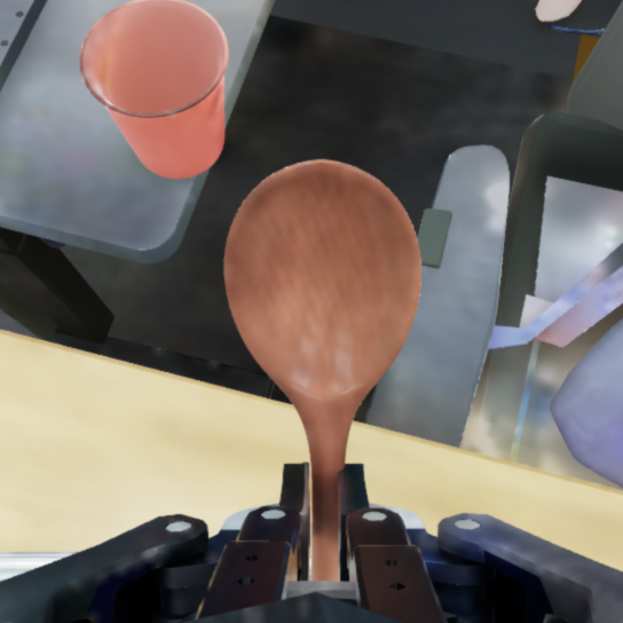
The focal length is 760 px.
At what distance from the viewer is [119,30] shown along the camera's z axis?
437 millimetres

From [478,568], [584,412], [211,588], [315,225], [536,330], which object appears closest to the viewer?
[211,588]

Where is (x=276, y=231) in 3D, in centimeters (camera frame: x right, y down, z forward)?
(-0.8, -1.7, 16.6)

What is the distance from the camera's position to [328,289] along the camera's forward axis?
17.7 centimetres

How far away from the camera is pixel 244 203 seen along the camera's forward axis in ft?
0.516

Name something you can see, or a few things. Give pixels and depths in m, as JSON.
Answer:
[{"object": "red cup", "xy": [147, 66], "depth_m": 0.467}, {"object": "brown wooden spoon", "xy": [302, 301], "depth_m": 0.179}]

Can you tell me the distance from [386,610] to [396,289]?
7.9cm

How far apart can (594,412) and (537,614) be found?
0.518m

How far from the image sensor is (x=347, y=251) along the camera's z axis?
0.559 ft

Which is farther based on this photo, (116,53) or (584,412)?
(584,412)

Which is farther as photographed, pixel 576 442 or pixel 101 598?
pixel 576 442

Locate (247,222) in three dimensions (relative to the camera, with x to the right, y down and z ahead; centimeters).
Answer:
(-1.3, -1.9, 16.1)

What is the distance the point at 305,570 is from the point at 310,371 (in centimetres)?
4.6

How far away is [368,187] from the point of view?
0.154m

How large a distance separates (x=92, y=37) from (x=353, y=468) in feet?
1.073

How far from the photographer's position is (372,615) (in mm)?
70

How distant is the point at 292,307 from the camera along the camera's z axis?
179 millimetres

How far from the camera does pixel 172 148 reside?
443 mm
